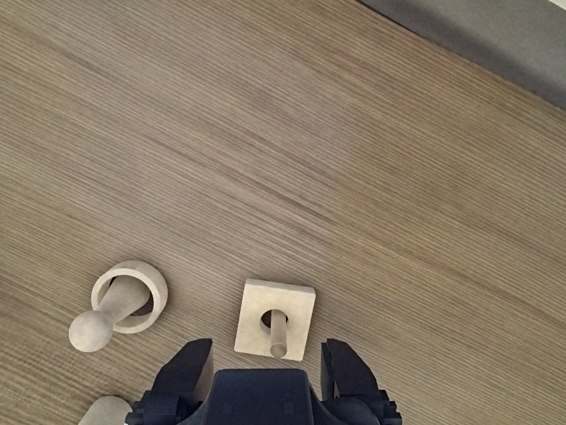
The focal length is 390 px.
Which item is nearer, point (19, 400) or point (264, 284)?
point (264, 284)

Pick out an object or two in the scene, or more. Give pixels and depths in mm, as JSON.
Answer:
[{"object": "square wooden block", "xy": [282, 301], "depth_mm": 232}, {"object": "wooden ring", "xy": [160, 291], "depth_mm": 229}]

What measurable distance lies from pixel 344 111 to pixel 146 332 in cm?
18.5

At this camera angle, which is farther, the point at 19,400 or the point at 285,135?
the point at 19,400

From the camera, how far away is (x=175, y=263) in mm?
239

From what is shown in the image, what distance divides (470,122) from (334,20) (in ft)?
0.320

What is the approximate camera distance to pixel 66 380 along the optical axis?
0.829ft

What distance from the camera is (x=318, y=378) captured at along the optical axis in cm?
25.4

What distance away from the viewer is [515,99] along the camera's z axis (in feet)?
0.734

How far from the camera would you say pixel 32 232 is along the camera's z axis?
0.768 ft

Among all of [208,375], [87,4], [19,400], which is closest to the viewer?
[208,375]

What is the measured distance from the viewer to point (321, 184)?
231 mm

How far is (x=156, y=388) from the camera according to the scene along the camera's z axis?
0.143m

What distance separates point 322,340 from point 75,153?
19.1 centimetres

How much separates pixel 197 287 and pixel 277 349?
7.1 cm

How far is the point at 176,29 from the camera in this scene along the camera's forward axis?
8.44 inches

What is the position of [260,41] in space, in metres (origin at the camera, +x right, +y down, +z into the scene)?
(-0.013, -0.096, 0.216)

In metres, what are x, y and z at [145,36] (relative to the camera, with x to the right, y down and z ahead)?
(-0.077, -0.098, 0.215)
